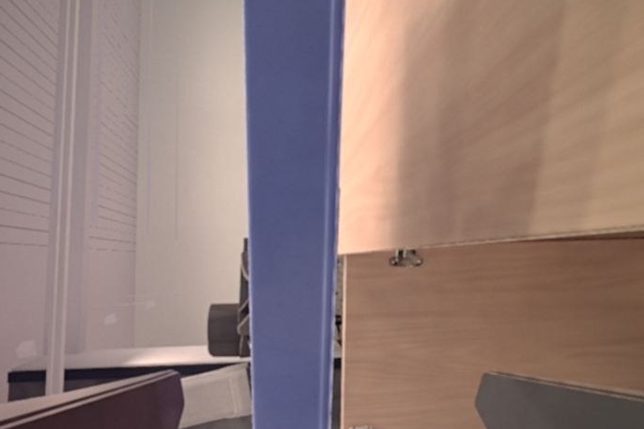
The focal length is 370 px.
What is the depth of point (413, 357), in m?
0.728
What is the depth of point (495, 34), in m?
0.193
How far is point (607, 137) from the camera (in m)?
0.131
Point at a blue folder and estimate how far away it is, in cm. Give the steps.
Location: (283, 247)
Edge pixels: (247, 215), (339, 215)
Size in the image = 339 - 247 = 92 px
Actual size: about 3.7 cm
Distance from the camera = focal length * actual size / size in the image = 370 * 3.7 / 92 = 14.9 cm
